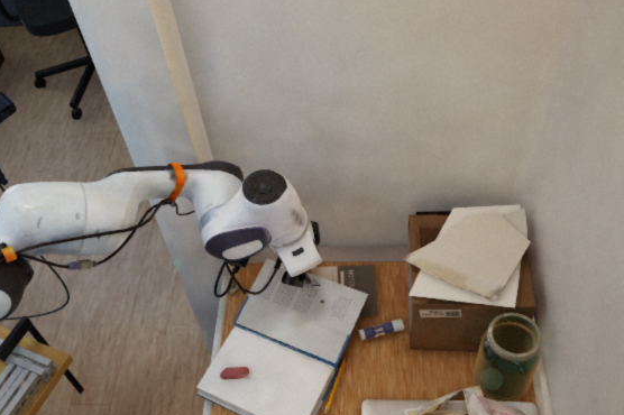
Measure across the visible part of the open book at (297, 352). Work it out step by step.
Actual size ≈ 23.5 cm
Edge pixels: (234, 320), (337, 372)
Size in pixels = sqrt((337 - 234)^2 + (372 - 320)^2) = 115 px
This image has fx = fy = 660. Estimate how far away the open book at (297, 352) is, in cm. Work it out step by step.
Distance from the camera = focal length * actual size / size in pixels = 660 * 23.5 / 115 = 134.9 cm
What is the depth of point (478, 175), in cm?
127.3
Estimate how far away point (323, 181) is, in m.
1.326
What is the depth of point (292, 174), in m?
1.320
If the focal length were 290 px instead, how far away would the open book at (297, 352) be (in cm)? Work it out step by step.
Distance from the camera = focal length * actual size / size in pixels = 290 * 23.5 / 115 = 59.3 cm
